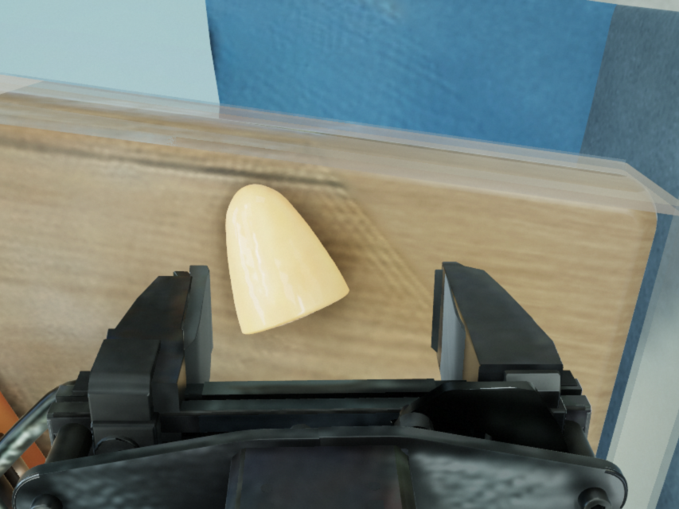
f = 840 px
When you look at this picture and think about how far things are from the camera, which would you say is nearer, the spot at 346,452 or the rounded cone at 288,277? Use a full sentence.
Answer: Of the spot at 346,452 and the rounded cone at 288,277, the camera is closer to the spot at 346,452.
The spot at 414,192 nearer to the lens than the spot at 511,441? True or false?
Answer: false
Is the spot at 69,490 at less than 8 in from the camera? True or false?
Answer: true
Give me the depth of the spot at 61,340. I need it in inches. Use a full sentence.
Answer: The depth of the spot at 61,340 is 11.7 in.
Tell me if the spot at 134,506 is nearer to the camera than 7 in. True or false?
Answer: true
